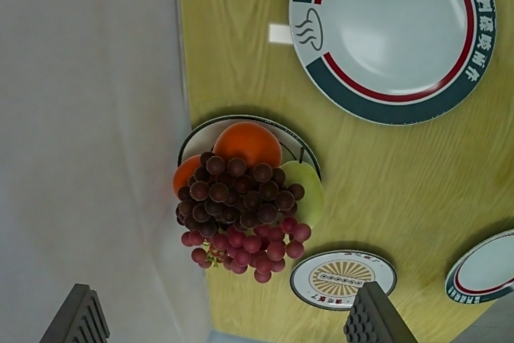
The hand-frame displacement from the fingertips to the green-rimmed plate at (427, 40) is 193 millimetres right, 101 millimetres up and 181 millimetres forward.
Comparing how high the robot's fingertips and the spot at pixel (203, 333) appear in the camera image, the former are higher.
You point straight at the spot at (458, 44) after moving 224 millimetres right and 103 millimetres up.
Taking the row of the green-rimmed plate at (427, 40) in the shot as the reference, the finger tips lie below it.
